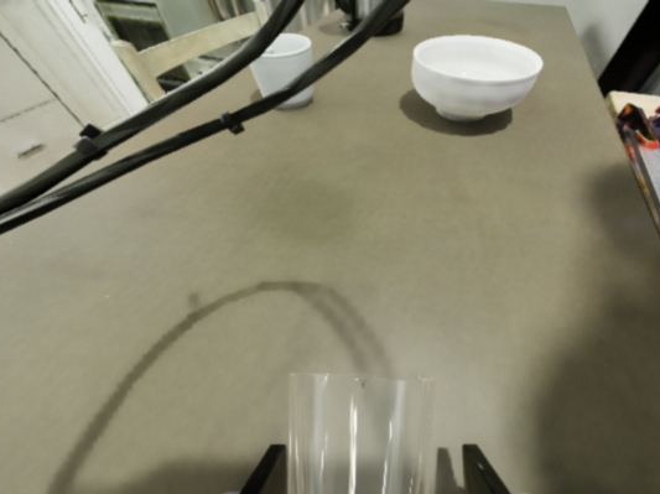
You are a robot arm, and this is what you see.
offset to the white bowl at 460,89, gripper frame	right: 10.6 cm, up: 31.0 cm and forward: 12.8 cm
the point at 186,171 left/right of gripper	left
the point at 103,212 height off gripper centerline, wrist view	up: 15.7 cm
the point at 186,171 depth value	30.3 cm
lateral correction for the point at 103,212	left: 27.1 cm
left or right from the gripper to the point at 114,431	left
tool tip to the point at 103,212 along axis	10.7 cm
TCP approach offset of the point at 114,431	1.8 cm
